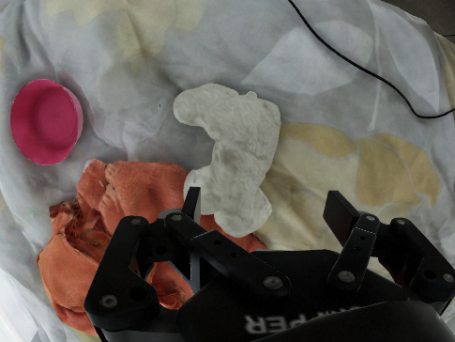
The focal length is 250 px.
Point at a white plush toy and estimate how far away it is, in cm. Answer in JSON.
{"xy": [253, 129], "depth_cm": 24.0}
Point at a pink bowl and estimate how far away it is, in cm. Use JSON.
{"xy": [44, 107], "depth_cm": 30.0}
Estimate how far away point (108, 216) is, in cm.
29.6
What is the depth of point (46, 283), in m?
0.274
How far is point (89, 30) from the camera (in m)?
0.241
